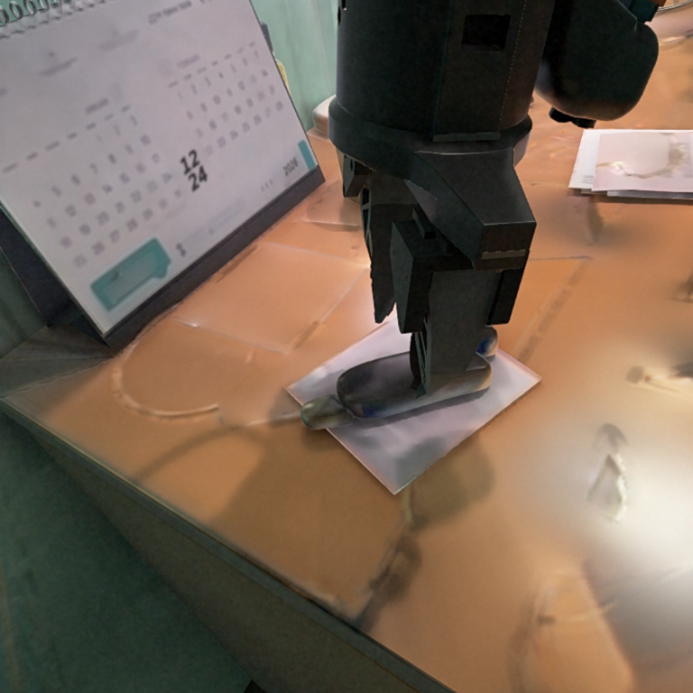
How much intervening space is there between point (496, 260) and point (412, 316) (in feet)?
0.126

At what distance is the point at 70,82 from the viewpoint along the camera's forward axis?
1.080ft

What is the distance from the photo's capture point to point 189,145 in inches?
15.43

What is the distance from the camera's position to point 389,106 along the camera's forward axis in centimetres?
16.8

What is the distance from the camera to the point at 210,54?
1.313ft

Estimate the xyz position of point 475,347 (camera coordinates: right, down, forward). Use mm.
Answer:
(49, 1, 205)

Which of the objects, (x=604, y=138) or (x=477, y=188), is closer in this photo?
(x=477, y=188)

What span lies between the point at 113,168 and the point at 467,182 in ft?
0.909

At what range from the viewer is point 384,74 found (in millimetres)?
164

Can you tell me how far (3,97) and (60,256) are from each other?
0.297 feet

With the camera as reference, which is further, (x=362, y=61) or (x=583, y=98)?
(x=583, y=98)

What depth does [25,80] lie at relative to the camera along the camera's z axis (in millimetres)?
311

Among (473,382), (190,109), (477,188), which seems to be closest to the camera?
(477,188)

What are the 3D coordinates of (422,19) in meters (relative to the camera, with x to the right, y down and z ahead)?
(0.021, -0.090, 0.150)

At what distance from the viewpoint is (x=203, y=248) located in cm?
40.7

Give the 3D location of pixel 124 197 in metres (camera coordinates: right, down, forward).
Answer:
(-0.147, -0.099, 0.359)

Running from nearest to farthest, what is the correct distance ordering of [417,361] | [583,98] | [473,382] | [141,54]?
1. [583,98]
2. [417,361]
3. [473,382]
4. [141,54]

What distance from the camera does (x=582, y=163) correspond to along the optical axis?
0.433 meters

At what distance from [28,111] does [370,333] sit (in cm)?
23.6

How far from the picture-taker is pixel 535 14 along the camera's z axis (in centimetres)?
15.6

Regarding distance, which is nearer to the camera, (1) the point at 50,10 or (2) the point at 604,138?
(1) the point at 50,10

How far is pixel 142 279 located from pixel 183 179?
0.080 meters

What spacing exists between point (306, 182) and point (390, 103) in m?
0.329
